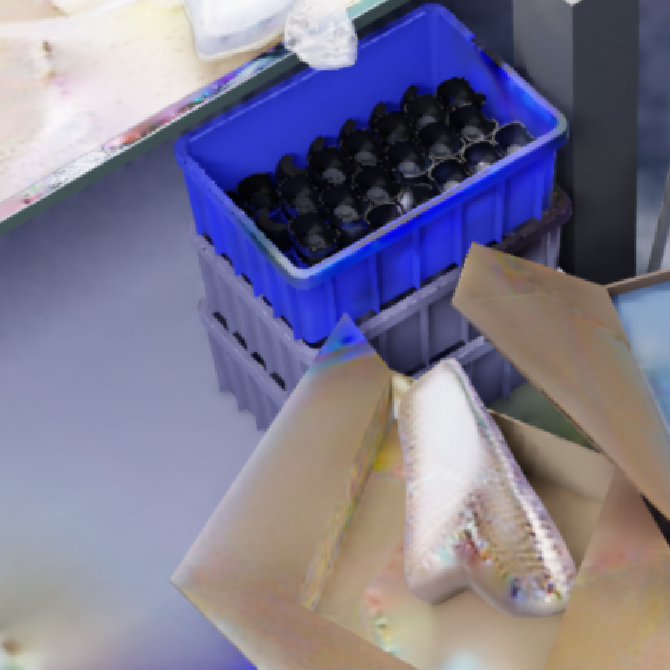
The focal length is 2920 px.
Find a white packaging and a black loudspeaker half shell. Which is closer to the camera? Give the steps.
White packaging: pixel (458, 551), depth: about 413.3 cm
Black loudspeaker half shell: pixel (480, 127), depth: about 468.0 cm
Comparison: 413.3 < 468.0
Closer: white packaging
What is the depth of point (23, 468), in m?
4.904
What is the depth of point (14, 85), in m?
4.475
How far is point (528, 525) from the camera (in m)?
4.125
